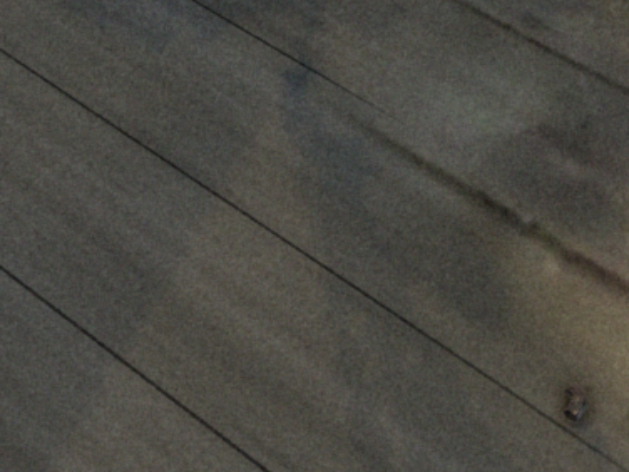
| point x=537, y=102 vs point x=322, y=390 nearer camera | Point x=322, y=390. |
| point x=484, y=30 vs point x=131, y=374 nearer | Point x=131, y=374. |
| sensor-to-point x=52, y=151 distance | 624mm. |
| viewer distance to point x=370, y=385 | 582mm. |
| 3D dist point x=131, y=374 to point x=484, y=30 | 347mm. |
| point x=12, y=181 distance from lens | 609mm. |
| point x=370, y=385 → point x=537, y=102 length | 236mm. |
